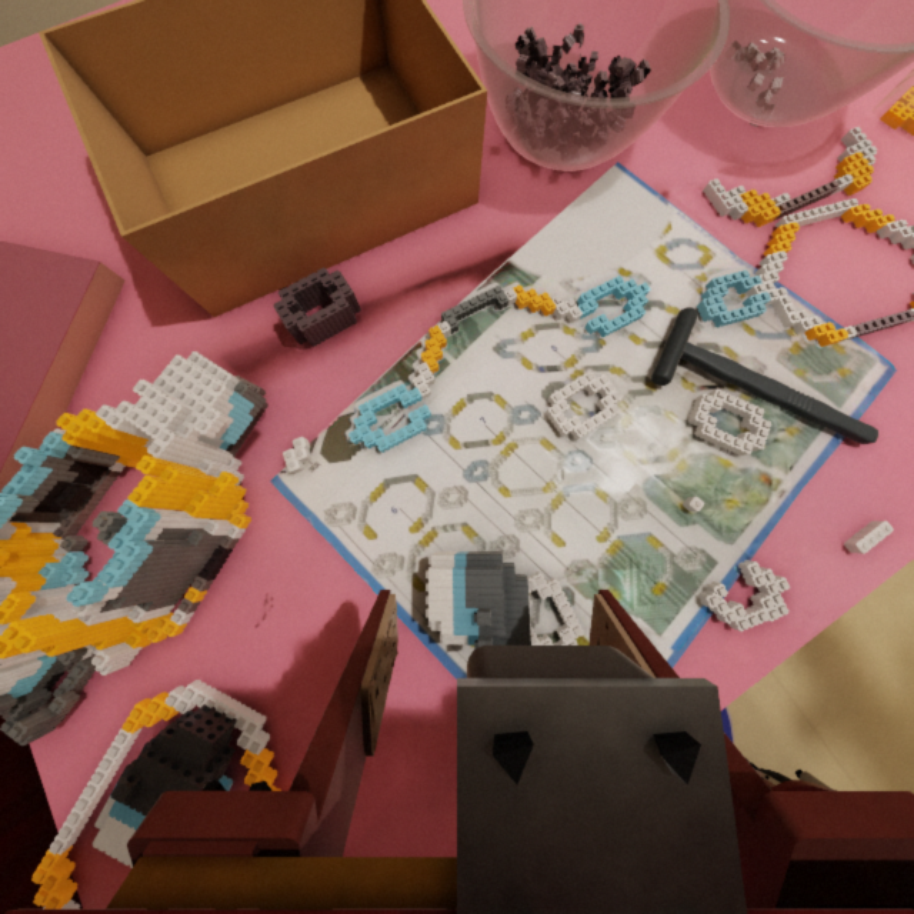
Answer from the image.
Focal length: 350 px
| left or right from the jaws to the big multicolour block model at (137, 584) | Left |
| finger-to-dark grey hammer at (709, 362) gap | 7 inches |
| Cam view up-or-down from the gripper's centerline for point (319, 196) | Up |
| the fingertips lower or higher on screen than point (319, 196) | Lower |
